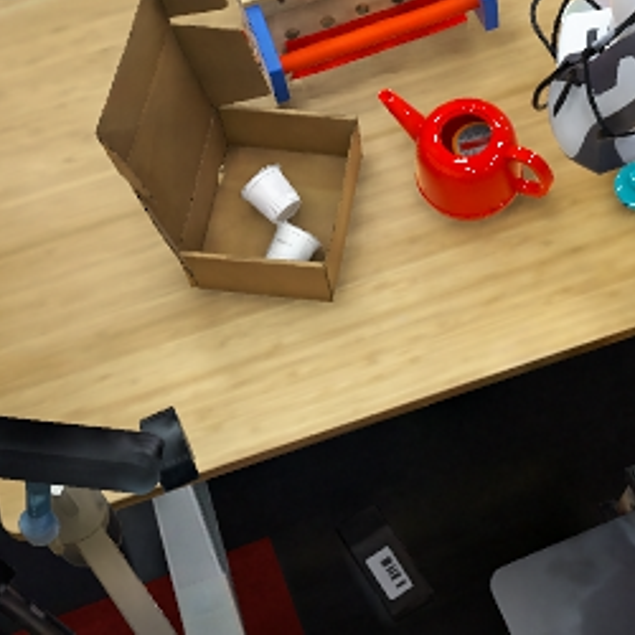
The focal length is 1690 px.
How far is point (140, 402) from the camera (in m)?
1.63
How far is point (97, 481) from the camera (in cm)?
109.0
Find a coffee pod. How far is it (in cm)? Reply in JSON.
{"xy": [267, 184], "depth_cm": 168.6}
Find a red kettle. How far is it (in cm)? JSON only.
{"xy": [478, 194], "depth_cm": 165.9}
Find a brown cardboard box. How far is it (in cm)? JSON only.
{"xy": [196, 72], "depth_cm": 164.5}
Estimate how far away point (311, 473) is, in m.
2.47
